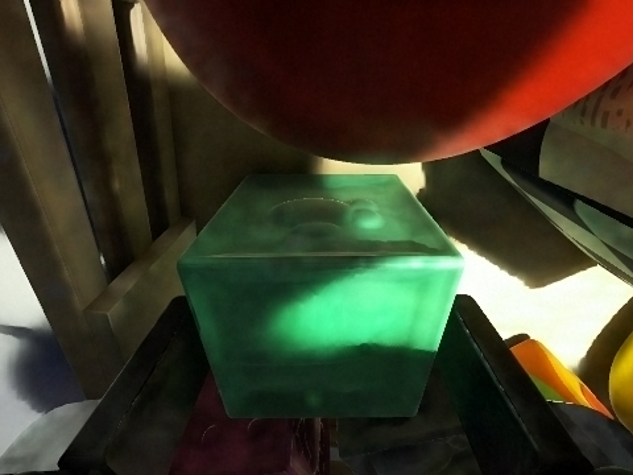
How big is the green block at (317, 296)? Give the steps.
Real size ~ 5.3 cm
Edges: (185, 296), (454, 296)
Apparent size = 454 - 185 = 269 px
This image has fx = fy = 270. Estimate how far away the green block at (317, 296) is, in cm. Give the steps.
Depth = focal length * real size / apparent size = 270 * 5.3 / 269 = 5.3 cm
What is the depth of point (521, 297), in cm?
12.4
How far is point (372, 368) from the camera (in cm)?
6.8
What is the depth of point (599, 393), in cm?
16.4
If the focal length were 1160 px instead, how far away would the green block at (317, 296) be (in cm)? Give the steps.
Depth = focal length * real size / apparent size = 1160 * 5.3 / 269 = 22.9 cm
